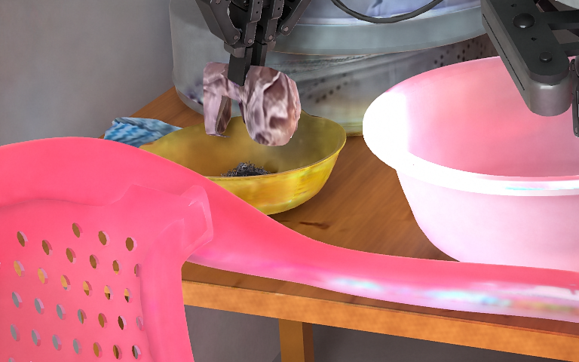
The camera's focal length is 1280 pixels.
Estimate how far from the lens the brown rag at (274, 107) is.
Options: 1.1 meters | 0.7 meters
1.1 meters

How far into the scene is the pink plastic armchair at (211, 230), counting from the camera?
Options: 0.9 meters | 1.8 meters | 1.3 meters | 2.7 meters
0.9 meters

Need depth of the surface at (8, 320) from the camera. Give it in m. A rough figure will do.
0.7 meters

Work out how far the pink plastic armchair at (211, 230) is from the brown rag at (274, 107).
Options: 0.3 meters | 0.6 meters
0.3 meters

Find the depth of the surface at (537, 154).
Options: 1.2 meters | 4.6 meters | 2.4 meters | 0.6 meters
1.2 meters

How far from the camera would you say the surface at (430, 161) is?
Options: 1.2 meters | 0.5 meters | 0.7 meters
1.2 meters

